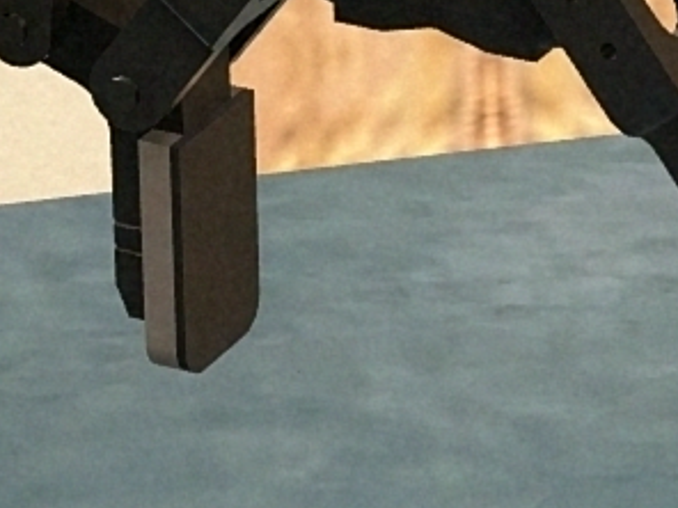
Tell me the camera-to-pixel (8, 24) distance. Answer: 824 mm or so.
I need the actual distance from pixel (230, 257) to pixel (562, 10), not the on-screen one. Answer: Roughly 88 mm.
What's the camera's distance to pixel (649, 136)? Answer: I'd estimate 781 mm.
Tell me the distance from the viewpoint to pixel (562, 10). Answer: Around 774 mm.
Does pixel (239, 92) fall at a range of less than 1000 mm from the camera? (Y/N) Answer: Y
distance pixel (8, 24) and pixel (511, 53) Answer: They're about 78 mm apart.
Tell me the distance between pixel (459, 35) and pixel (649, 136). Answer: Roughly 31 mm in a straight line.
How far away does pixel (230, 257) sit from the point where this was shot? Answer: I'd estimate 843 mm.
